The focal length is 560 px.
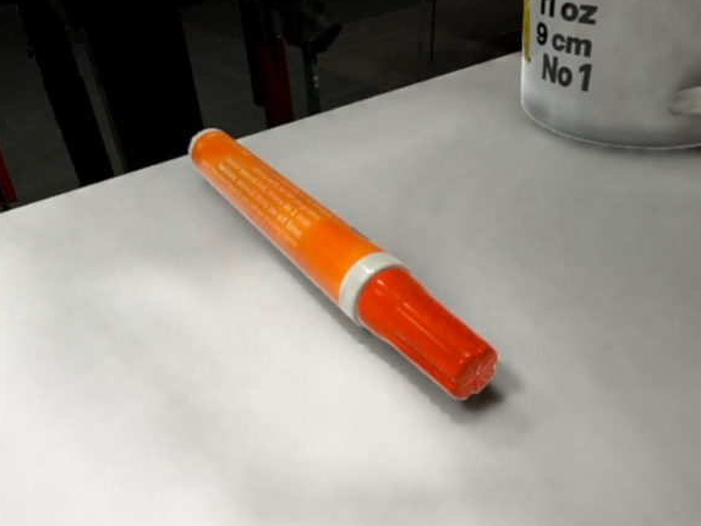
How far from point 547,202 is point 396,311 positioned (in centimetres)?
7.9

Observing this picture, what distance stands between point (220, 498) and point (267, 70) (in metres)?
0.40

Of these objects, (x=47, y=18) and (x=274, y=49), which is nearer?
(x=274, y=49)

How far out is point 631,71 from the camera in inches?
6.89

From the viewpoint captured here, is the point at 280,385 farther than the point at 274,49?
No

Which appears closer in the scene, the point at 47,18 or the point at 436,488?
the point at 436,488

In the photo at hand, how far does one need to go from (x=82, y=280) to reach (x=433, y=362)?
98mm

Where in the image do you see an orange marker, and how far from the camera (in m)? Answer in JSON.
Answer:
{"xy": [338, 247], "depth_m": 0.124}

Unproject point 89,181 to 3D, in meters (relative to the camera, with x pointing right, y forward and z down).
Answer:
(-0.578, 1.220, -0.180)

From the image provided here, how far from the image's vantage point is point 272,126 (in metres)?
0.47

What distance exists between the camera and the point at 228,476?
0.10 m

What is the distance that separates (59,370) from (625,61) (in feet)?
0.58

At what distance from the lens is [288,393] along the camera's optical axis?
0.366 ft

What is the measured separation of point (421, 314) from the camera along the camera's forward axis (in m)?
0.11

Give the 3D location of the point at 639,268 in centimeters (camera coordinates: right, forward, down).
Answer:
(6.9, 13.9, 0.1)

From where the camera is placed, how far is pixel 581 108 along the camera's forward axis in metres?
0.19

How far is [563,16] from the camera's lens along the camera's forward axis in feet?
0.59

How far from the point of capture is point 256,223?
15.1 cm
